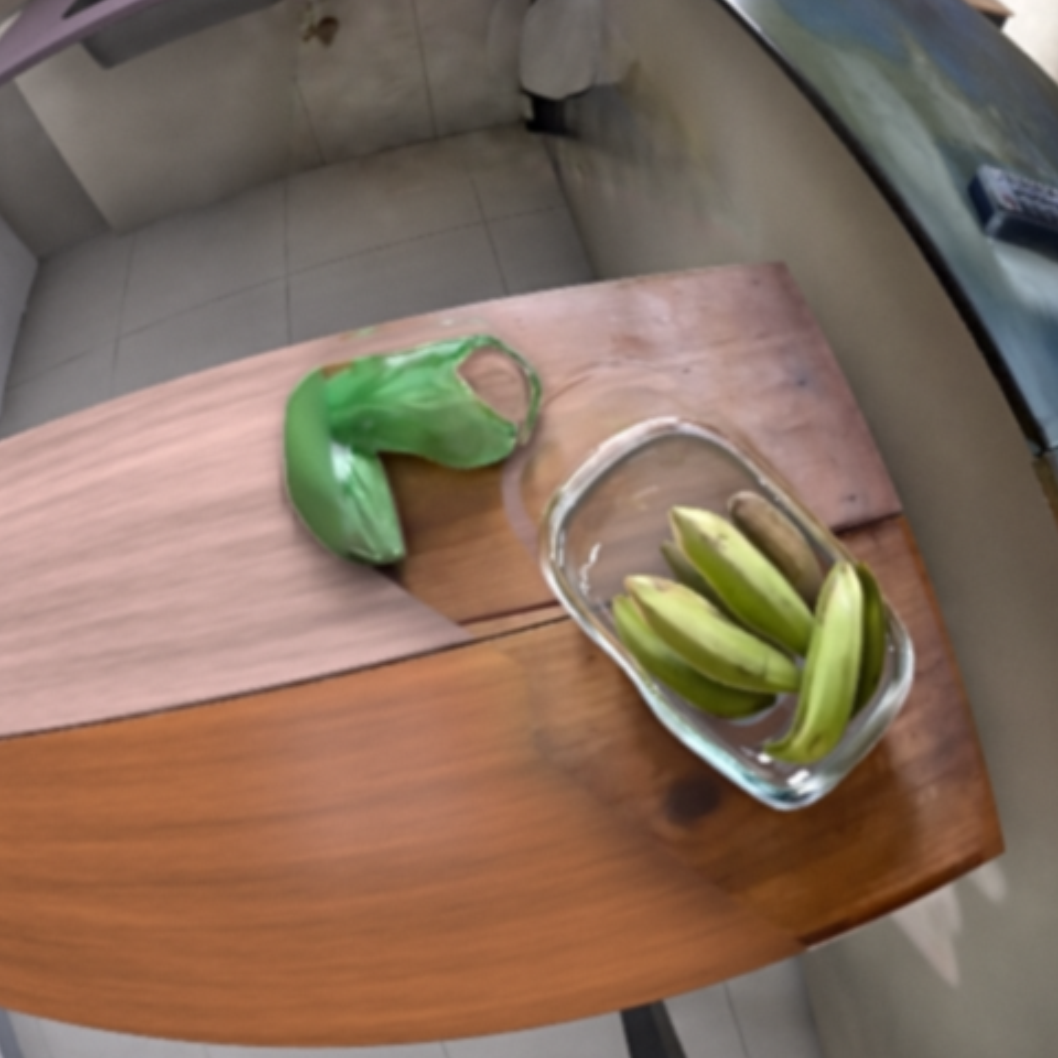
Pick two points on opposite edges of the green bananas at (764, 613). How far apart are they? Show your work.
Real size ≈ 13.2 cm
Edges: (701, 711), (808, 547)
Apparent size = √((808 − 701)² + (711 − 547)²) = 196 px
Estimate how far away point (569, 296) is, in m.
0.559
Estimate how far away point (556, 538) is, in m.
0.414
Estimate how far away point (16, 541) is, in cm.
46.0
